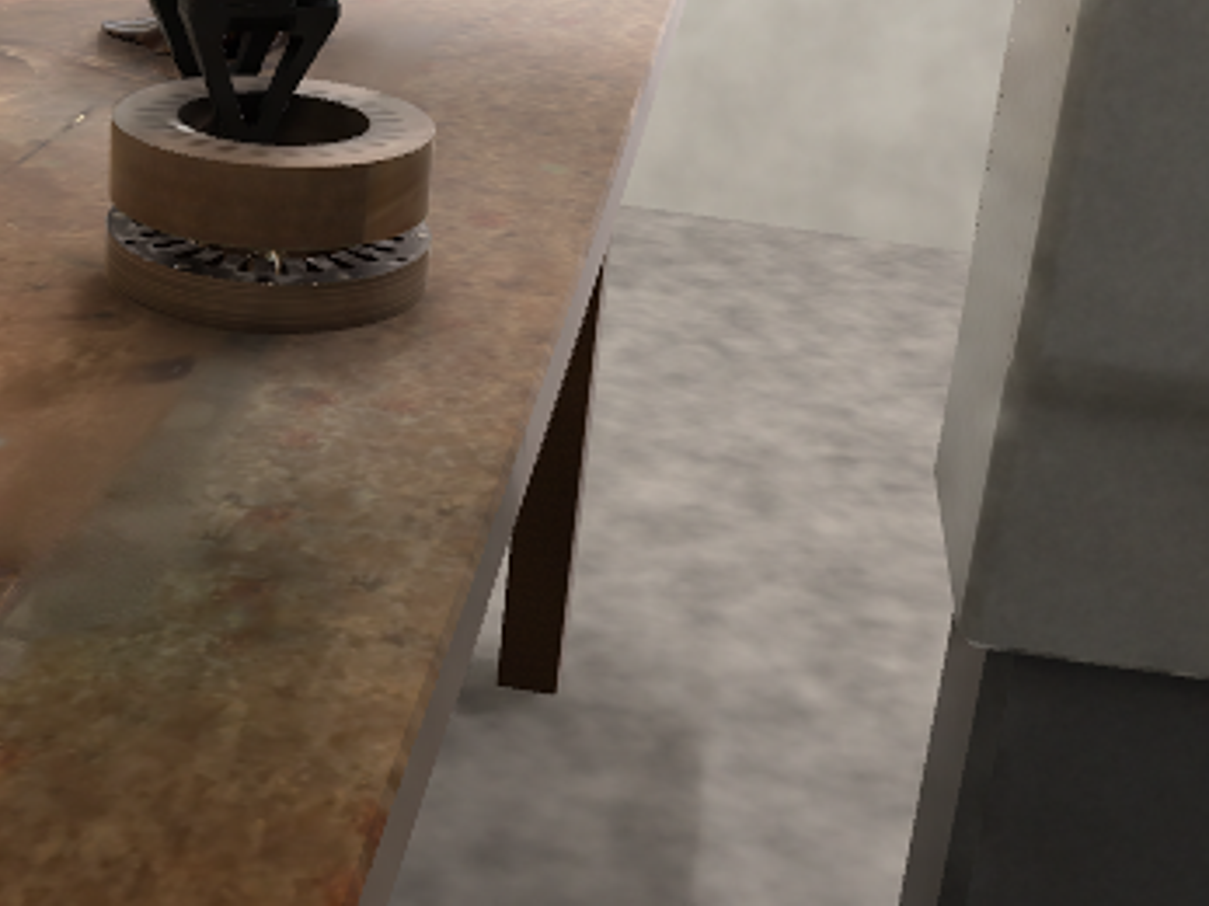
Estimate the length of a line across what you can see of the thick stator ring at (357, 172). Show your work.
Physical size ≈ 13.3 cm
Edge pixels: (108, 160), (431, 169)
Size in pixels = √((431 - 108)² + (169 - 160)²) = 323 px
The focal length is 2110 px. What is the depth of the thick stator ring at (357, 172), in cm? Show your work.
Distance = focal length × physical size / size in pixels = 2110 × 13.3 / 323 = 86.9 cm
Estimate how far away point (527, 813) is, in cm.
188.4
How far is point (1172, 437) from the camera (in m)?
0.800
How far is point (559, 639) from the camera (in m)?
2.044
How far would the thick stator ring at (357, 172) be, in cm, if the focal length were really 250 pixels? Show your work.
Distance = focal length × physical size / size in pixels = 250 × 13.3 / 323 = 10.3 cm
